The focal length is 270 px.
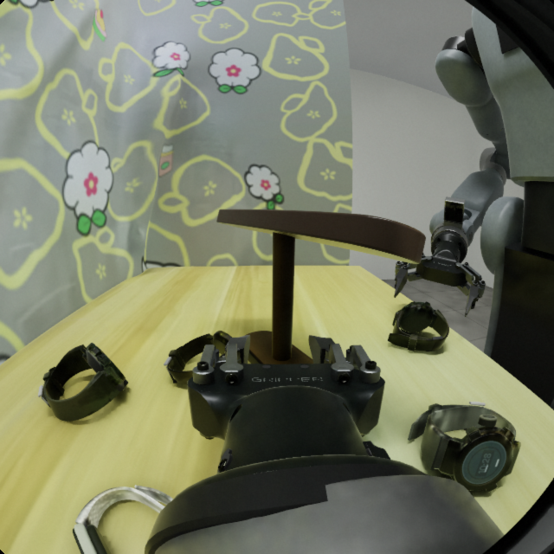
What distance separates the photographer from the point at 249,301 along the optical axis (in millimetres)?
445

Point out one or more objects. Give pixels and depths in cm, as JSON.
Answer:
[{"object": "white fitness band", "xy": [140, 495], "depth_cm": 10.0}, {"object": "watch stand", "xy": [411, 249], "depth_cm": 11.6}]

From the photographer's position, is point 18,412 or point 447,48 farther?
point 447,48

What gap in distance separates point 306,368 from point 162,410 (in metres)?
0.138

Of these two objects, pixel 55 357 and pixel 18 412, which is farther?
pixel 55 357

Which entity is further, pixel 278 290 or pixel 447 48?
pixel 447 48

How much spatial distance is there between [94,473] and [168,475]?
0.053m

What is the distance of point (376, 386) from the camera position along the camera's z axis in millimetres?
108

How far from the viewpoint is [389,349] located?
289 mm

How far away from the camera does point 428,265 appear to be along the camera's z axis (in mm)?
374

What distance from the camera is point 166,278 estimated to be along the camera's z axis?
58.0cm

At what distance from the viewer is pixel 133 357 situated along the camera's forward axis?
25.9cm

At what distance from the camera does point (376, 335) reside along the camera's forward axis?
12.77 inches

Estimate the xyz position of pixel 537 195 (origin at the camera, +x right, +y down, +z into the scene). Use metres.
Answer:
(0.346, -0.109, 0.222)

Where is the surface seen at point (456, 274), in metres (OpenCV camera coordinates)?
(0.271, -0.003, 0.342)

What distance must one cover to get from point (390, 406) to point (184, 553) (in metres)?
0.217

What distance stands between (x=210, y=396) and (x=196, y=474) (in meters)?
0.085

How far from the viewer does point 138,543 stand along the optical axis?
0.076 m
